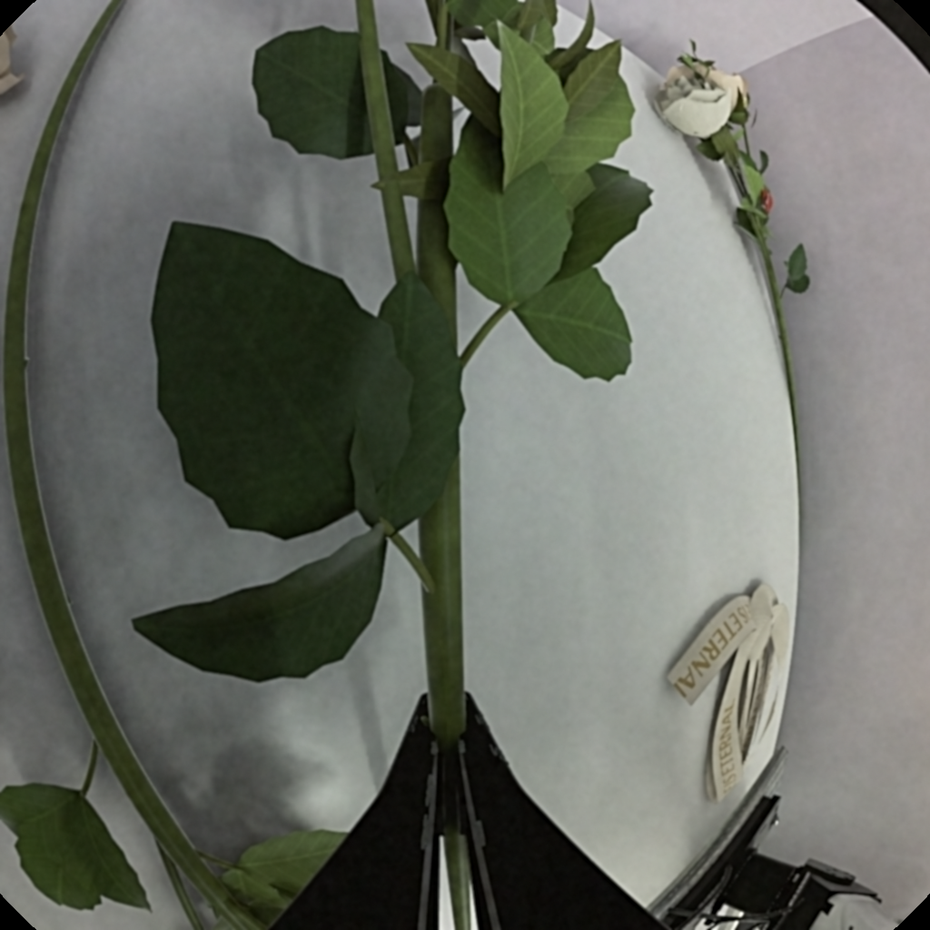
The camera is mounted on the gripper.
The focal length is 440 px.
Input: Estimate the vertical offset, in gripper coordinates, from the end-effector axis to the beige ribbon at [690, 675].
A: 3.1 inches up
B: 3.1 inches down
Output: B
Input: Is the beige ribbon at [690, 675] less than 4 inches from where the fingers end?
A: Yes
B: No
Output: B
